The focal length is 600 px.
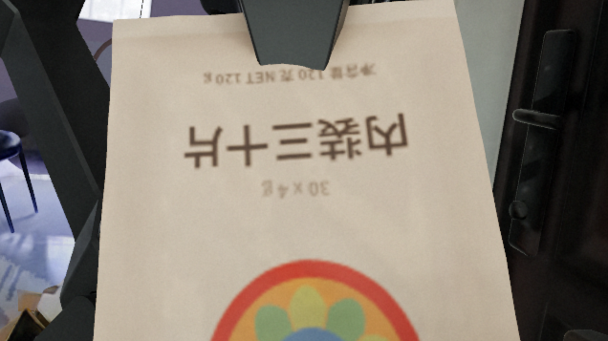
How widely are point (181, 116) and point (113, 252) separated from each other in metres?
0.033

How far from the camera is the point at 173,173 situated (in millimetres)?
130

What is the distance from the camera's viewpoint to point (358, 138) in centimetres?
13.1

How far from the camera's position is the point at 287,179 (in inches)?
5.06

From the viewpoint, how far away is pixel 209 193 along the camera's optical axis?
128 mm

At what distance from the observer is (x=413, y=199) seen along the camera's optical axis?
126 millimetres

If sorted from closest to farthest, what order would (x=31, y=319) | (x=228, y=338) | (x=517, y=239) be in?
(x=228, y=338) < (x=517, y=239) < (x=31, y=319)

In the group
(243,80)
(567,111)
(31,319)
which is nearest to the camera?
(243,80)

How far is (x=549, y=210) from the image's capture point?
3.523 ft

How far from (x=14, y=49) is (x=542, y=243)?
0.965 m

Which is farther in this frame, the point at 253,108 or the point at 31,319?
the point at 31,319

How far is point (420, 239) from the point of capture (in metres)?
0.122

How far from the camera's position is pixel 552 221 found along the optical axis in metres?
1.064

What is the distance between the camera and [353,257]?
0.399 ft

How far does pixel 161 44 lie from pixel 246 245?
0.057 meters

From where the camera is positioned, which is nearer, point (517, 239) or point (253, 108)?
point (253, 108)

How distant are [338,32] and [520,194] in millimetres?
1051

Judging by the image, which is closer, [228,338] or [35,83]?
[228,338]

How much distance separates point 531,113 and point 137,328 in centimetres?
98.8

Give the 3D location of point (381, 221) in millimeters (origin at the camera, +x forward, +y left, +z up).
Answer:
(124, -16, -10)

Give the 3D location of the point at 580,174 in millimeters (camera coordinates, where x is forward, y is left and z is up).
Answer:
(1002, -446, -5)

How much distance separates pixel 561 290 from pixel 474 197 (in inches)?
39.08

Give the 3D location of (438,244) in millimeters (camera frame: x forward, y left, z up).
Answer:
(122, -26, -14)
